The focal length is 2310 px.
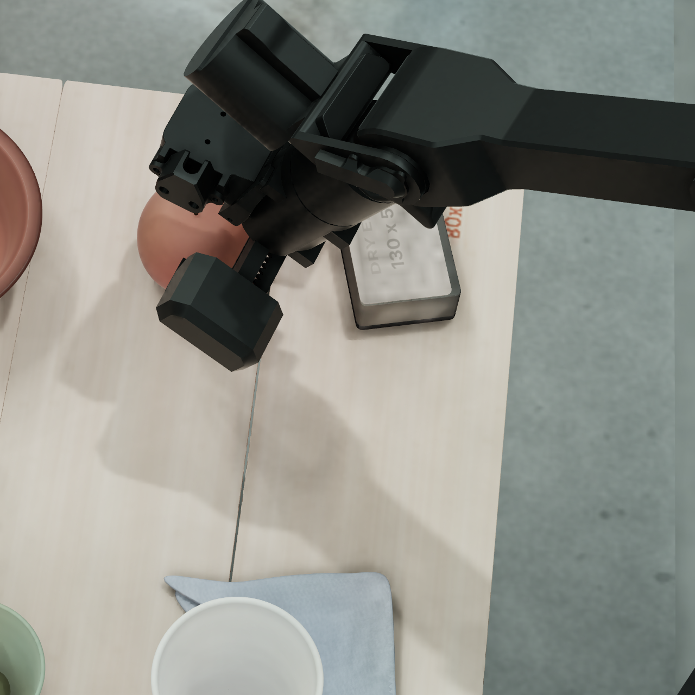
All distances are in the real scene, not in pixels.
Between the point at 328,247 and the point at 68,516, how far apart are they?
0.241m

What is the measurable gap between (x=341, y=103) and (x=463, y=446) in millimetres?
293

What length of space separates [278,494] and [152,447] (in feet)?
0.264

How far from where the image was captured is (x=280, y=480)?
137.3 centimetres

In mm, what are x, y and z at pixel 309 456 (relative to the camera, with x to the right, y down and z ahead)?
(-23, 65, 1381)

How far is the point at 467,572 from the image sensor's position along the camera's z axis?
4.447ft

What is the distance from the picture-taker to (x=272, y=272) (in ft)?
4.267

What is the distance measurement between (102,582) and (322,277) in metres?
0.242

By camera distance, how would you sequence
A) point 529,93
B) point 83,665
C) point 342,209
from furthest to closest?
1. point 83,665
2. point 342,209
3. point 529,93

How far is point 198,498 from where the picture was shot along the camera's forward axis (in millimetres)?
1363

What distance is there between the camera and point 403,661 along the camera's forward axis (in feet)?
4.356

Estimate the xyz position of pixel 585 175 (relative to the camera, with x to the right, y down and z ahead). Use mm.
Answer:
(113, -81, 1096)

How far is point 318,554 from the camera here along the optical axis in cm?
135.3

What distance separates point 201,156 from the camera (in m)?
1.257

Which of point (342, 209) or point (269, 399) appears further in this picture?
point (269, 399)

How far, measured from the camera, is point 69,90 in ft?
4.867

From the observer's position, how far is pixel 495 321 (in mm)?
1432

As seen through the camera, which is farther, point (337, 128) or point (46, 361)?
point (46, 361)

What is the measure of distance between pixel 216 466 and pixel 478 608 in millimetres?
176

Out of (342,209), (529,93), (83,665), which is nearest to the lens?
(529,93)

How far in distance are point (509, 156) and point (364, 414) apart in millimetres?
318

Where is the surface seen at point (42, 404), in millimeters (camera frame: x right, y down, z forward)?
(-182, 34, 1382)
